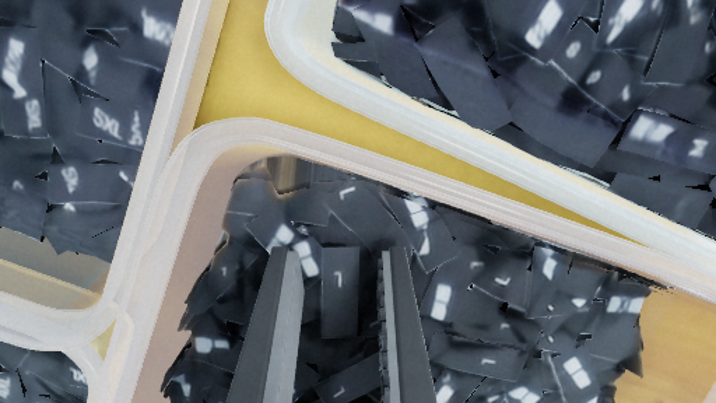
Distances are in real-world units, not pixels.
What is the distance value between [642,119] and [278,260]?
10.5cm

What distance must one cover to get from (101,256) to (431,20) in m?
0.117

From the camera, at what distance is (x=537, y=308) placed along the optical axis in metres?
0.132

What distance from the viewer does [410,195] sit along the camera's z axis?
12.6 centimetres

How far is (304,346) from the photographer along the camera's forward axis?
0.137 meters

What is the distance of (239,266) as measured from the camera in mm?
128

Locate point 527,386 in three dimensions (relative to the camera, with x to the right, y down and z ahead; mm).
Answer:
(56, 61, 138)

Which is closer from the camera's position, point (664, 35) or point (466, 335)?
point (664, 35)

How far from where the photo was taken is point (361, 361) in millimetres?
134

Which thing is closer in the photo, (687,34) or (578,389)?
(687,34)

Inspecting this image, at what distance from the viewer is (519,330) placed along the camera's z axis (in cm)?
13.4

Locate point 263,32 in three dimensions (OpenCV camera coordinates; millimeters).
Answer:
(-30, -53, 132)

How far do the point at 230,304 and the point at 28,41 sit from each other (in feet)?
0.303

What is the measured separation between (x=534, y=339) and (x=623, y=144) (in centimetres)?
6.6

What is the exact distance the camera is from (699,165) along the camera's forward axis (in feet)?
0.376

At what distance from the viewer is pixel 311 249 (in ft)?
0.418

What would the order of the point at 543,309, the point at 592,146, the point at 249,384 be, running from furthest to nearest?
the point at 543,309
the point at 592,146
the point at 249,384
